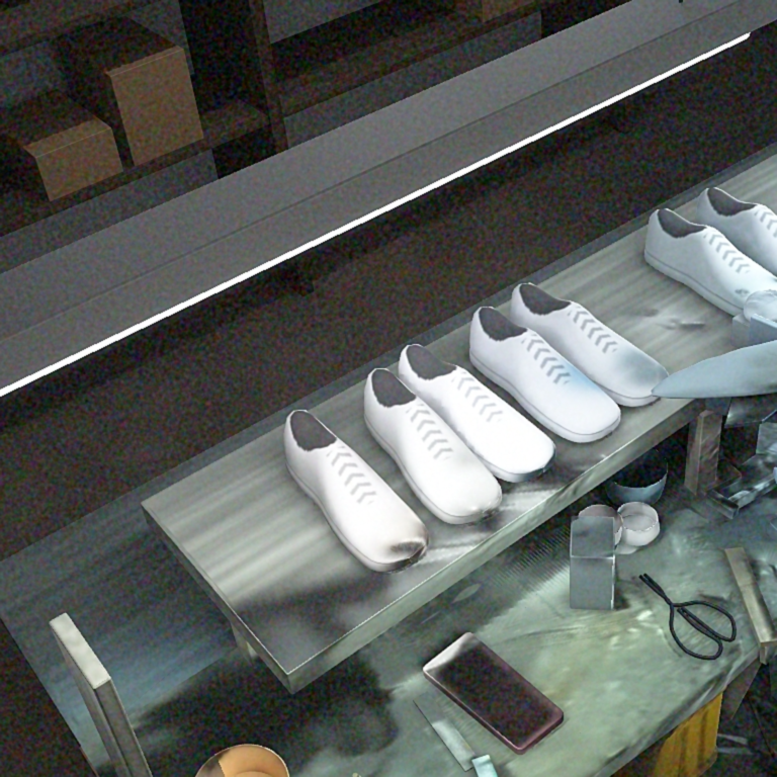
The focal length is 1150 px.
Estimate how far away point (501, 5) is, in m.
3.33
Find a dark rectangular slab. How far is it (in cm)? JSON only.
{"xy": [489, 683], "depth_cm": 154.0}
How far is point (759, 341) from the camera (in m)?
1.68
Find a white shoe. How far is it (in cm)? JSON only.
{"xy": [576, 406], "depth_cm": 160.8}
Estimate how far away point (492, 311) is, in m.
1.72
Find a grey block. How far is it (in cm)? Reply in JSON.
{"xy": [598, 573], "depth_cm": 158.0}
